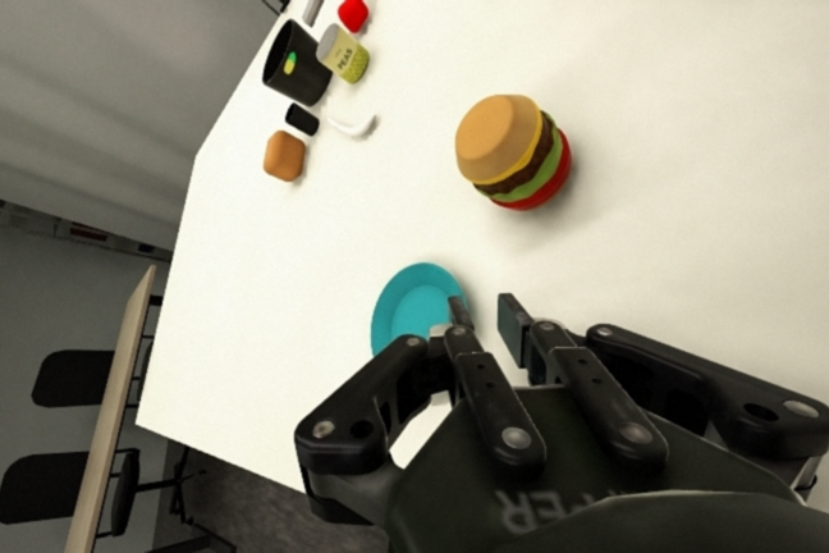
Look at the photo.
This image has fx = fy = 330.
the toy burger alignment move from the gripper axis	2.1 cm to the right / 6.9 cm up
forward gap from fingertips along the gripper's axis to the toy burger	2.1 cm
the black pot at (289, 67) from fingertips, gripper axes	19.7 cm to the left / 19.7 cm up / 34.9 cm forward
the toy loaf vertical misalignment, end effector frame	7.8 cm up
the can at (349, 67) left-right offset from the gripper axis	10.8 cm to the left
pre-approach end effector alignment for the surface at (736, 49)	11.2 cm to the right / 12.3 cm up
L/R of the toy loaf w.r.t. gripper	Left
